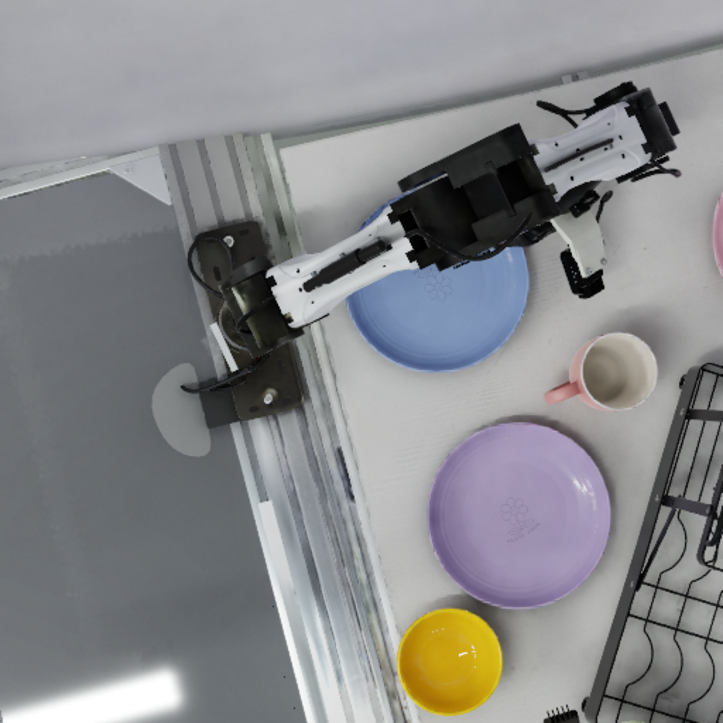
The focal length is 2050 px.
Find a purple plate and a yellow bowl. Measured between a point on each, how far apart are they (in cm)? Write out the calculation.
Purple plate: at (500, 504), depth: about 220.4 cm
Yellow bowl: at (458, 678), depth: about 218.5 cm
Offset in the image plane: about 19.0 cm
Depth offset = 220.4 - 218.5 = 1.9 cm
Straight-line distance = sqrt(offset in the image plane^2 + depth offset^2) = sqrt(19.0^2 + 1.9^2) = 19.1 cm
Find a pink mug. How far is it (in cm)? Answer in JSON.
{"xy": [607, 383], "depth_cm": 222.0}
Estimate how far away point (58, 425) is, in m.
2.161
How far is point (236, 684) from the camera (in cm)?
216.9
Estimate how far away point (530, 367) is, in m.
2.217
